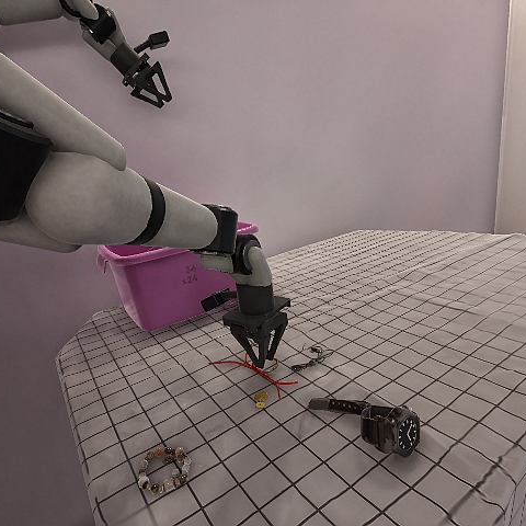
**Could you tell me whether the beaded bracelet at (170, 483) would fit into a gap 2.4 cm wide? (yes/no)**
no

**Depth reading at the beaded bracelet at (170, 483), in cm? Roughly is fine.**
39

